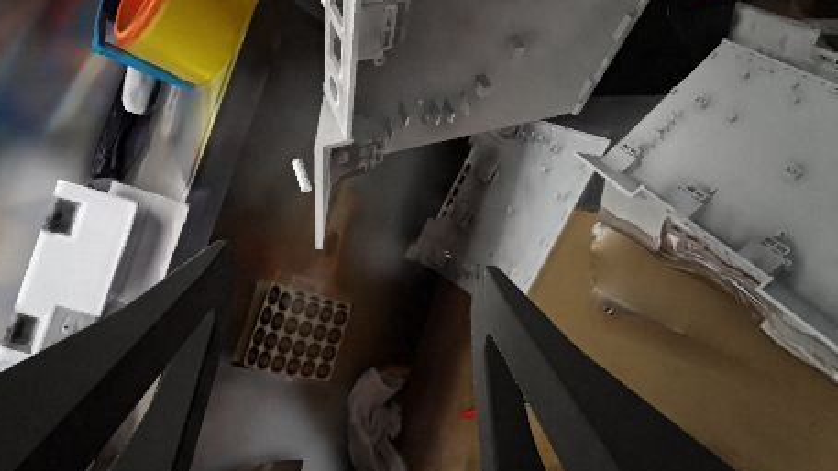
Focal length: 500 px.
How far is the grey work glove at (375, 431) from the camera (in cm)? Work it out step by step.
Real size: about 6.1 cm
Edge pixels: (348, 432), (397, 431)
Size in pixels = sqrt((397 - 348)^2 + (432 - 431)^2) = 49 px
Distance = focal length * real size / size in pixels = 500 * 6.1 / 49 = 62.2 cm
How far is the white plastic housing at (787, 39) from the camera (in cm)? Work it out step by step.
Real size: about 3.4 cm
Edge pixels: (779, 61), (795, 20)
Size in pixels = sqrt((795 - 779)^2 + (61 - 20)^2) = 44 px
Distance = focal length * real size / size in pixels = 500 * 3.4 / 44 = 38.6 cm
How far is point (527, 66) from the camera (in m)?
0.215
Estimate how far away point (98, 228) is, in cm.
26.9
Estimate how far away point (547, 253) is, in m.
0.558
